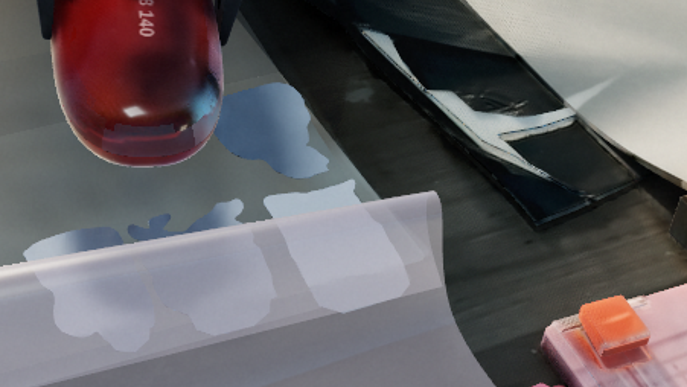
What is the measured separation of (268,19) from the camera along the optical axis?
0.831 meters

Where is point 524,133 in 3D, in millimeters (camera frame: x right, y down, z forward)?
(89, -29, 783)

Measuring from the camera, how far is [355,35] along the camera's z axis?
0.821 m

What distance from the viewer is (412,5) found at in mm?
847

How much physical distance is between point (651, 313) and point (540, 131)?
0.127 metres

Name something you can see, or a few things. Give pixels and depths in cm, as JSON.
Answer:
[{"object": "plastic sheet", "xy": [367, 192], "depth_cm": 74.2}, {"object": "black wrapper", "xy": [460, 64], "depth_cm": 81.5}, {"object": "red oval case", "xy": [125, 84], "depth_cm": 62.8}]

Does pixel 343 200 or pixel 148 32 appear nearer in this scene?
pixel 148 32

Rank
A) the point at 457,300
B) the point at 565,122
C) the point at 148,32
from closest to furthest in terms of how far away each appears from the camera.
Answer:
the point at 148,32, the point at 457,300, the point at 565,122

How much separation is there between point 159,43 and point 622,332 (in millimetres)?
225

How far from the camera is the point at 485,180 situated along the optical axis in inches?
30.05

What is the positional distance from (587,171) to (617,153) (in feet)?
0.076

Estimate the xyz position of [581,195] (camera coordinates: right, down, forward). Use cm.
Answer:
(11.2, 0.1, 75.5)

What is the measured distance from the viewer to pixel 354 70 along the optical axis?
810mm

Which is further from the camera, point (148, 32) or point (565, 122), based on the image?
point (565, 122)

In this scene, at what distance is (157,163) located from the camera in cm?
62.7

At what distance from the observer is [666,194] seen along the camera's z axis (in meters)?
0.771

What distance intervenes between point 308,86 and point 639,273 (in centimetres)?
18.9

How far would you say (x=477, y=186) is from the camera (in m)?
0.760
